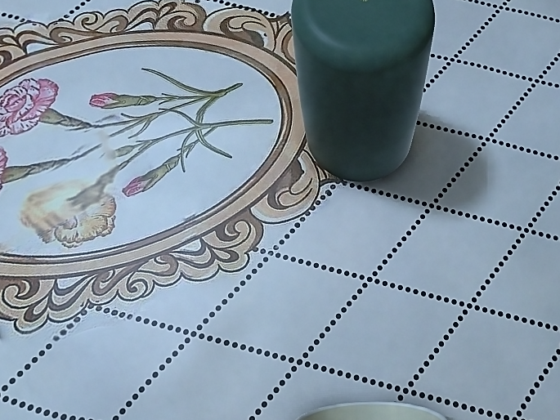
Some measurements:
From the lens, the spot at (374,306) is about 0.225 m away.
The dark green cup at (342,60) and the spot at (223,99) differ in depth, and the closer of them is the dark green cup at (342,60).
The depth at the spot at (362,405) is 0.204 m.
The depth of the spot at (522,105) is 0.253 m.
Along the camera's viewing axis, the spot at (486,182) is 0.238 m out.
From where the picture was taken, the spot at (449,132) is about 0.255 m away.
The spot at (98,364) sits 0.244 m from the camera.
